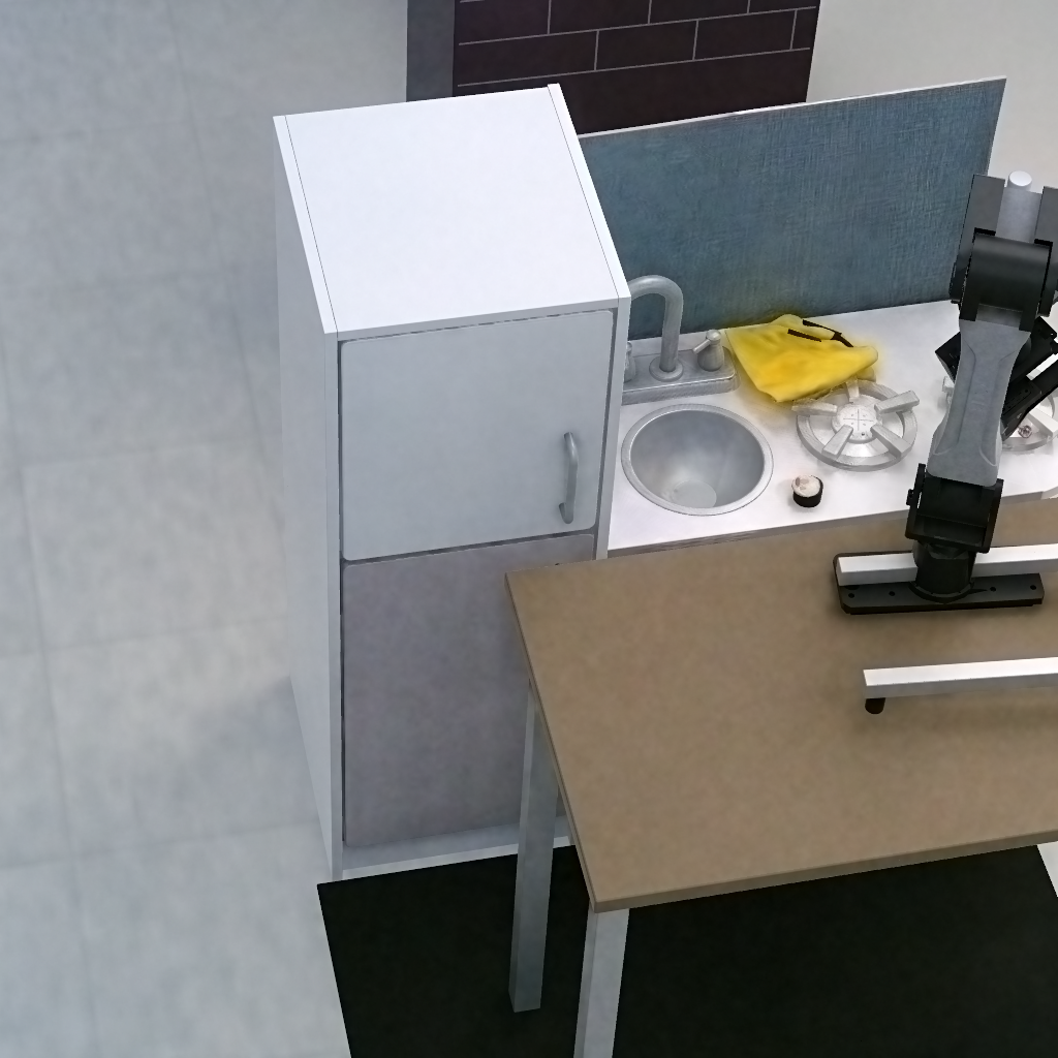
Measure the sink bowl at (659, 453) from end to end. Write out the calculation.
True size ≈ 16.1 cm
Endpoints: (621, 460), (772, 460)
Size in pixels = 772 - 621 = 151 px
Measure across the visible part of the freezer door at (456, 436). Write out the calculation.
True size ≈ 26.0 cm
Endpoints: (339, 451), (604, 419)
Size in pixels = √((604 - 339)² + (451 - 419)²) = 267 px
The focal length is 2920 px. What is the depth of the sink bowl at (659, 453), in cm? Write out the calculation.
Distance = focal length · true size / size in pixels = 2920 · 16.1 / 151 = 311.3 cm
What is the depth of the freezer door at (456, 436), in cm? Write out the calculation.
Distance = focal length · true size / size in pixels = 2920 · 26.0 / 267 = 284.3 cm
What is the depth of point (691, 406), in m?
3.151
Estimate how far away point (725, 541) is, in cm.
304.3
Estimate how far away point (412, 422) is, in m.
2.789
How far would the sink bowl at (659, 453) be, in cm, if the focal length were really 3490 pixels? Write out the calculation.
Distance = focal length · true size / size in pixels = 3490 · 16.1 / 151 = 372.1 cm
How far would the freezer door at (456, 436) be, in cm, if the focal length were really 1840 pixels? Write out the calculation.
Distance = focal length · true size / size in pixels = 1840 · 26.0 / 267 = 179.2 cm
